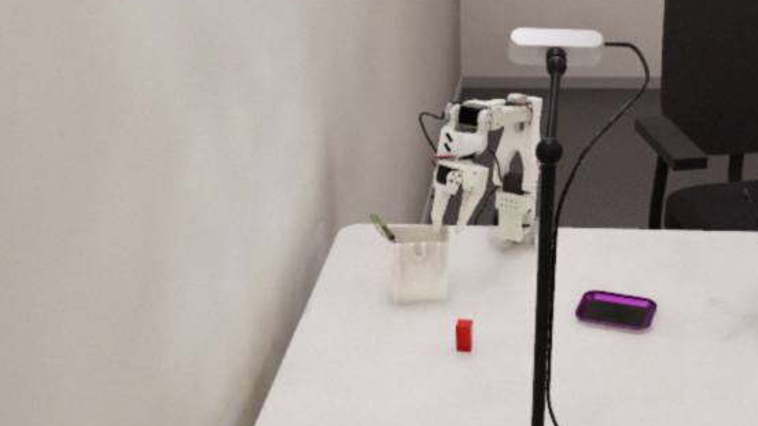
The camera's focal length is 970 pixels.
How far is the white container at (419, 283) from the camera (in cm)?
142.4
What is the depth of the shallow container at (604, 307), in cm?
137.8
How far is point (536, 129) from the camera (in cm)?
147.0
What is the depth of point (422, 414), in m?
1.197
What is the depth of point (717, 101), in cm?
227.7
